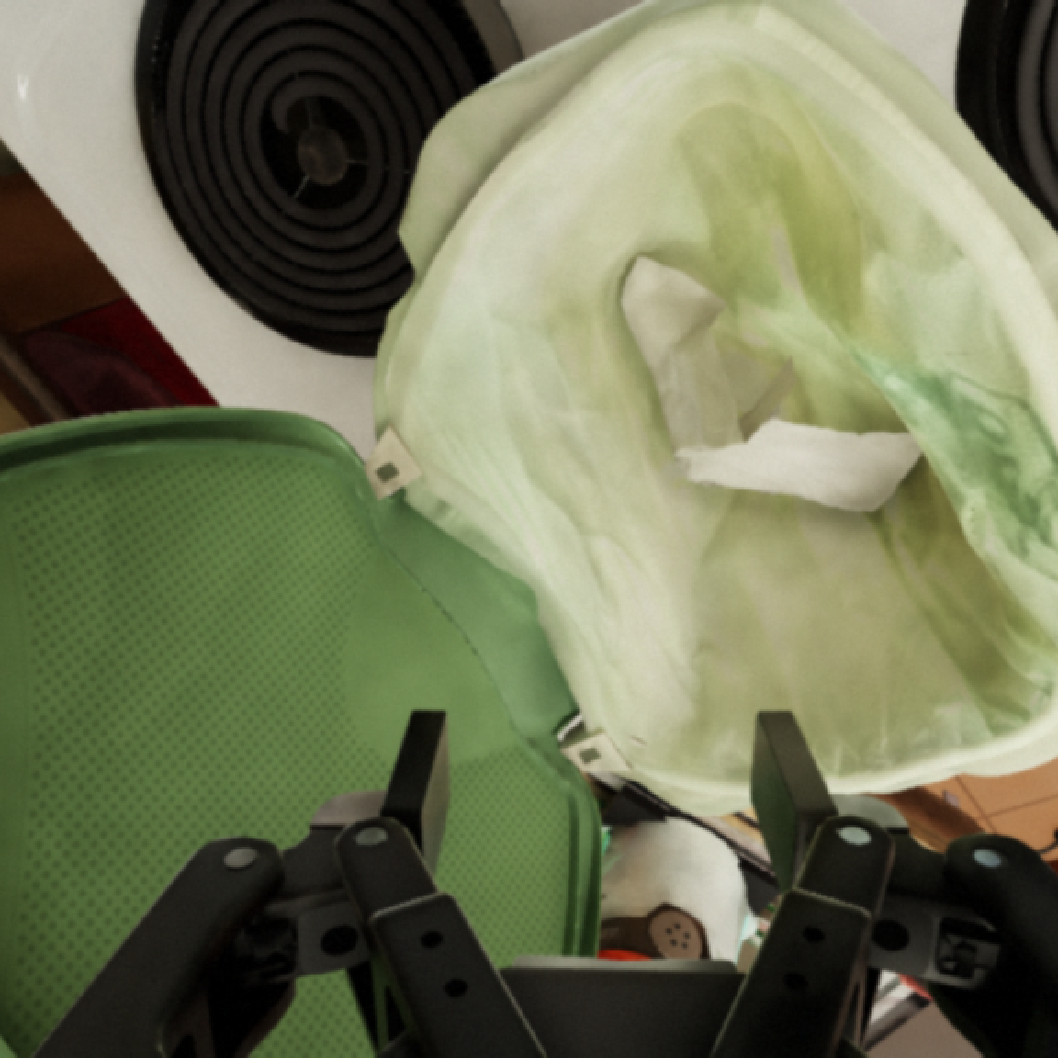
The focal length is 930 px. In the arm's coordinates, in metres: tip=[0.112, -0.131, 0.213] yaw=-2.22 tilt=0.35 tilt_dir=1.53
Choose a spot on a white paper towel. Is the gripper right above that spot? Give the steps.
White paper towel: pixel (667, 298)
Where the gripper would land: (730, 414)
Offset right in the image ≈ -0.040 m
Offset up in the image ≈ 0.026 m
Image right, in the arm's axes = (cos(yaw), sin(yaw)) = (cos(-2.22), sin(-2.22)) = (-0.605, -0.797)
Image up, in the arm's axes = (-sin(yaw), cos(yaw)) = (0.797, -0.605)
Move = offset right * image right + offset up * image up = -0.040 * (-0.605, -0.797) + 0.026 * (0.797, -0.605) = (0.045, 0.016) m
Target = tip + move = (0.112, -0.131) + (0.045, 0.016) = (0.157, -0.115) m
Distance to move = sqrt(0.045^2 + 0.016^2) = 0.048 m
Lined up (within 0.02 m)? 0.048 >= 0.02, so no
